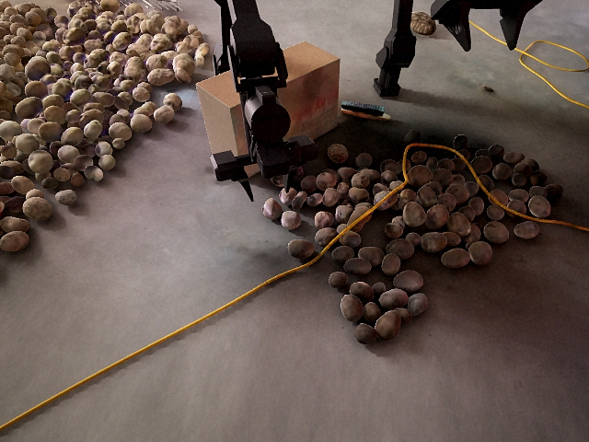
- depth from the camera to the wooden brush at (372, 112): 99.7 cm
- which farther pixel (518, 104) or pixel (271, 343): Pixel (518, 104)
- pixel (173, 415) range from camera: 51.7 cm
